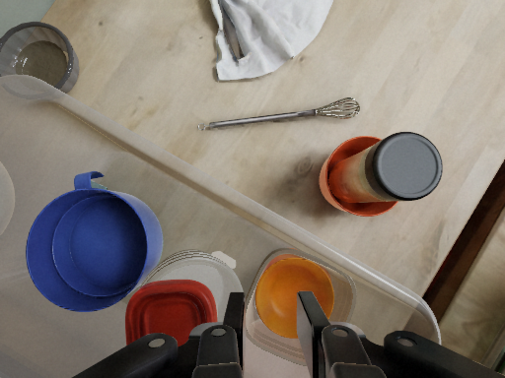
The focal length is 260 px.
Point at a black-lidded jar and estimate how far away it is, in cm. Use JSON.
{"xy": [342, 177], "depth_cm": 24.0}
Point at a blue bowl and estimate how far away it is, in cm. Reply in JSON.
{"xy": [78, 275], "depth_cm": 26.4}
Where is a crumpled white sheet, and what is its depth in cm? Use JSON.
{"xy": [263, 39], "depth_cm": 29.4}
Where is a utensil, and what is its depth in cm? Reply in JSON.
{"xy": [234, 43], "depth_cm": 29.3}
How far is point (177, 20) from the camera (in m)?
0.302
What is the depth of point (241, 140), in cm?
29.2
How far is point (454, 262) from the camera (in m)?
0.360
